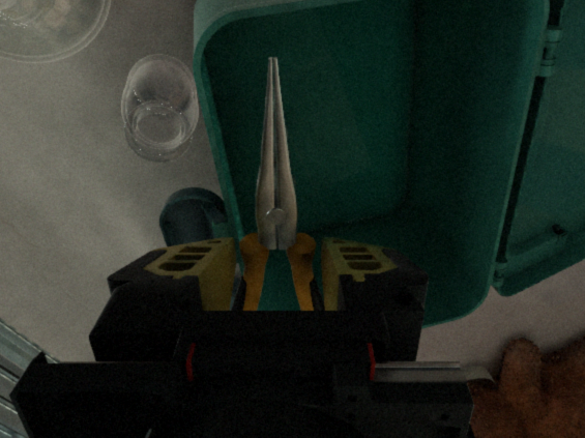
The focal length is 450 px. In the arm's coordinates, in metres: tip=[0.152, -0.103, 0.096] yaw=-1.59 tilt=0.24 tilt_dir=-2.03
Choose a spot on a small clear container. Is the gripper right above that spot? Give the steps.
Small clear container: pixel (156, 110)
Going straight down, the gripper lands at: (238, 113)
Offset right in the picture ~ -0.047 m
Offset up in the picture ~ 0.036 m
Picture right, in the arm's axes = (cos(yaw), sin(yaw)) = (cos(-1.59), sin(-1.59)) = (-0.019, -1.000)
Picture up, in the arm's axes = (-sin(yaw), cos(yaw)) = (1.000, -0.019)
Move = offset right * picture right + offset up * picture up = -0.047 * (-0.019, -1.000) + 0.036 * (1.000, -0.019) = (0.037, 0.046) m
Goal = tip + move = (0.152, -0.103) + (0.037, 0.046) = (0.189, -0.057) m
Distance to move = sqrt(0.037**2 + 0.046**2) = 0.059 m
Lined up (within 0.02 m)? 0.059 >= 0.02, so no
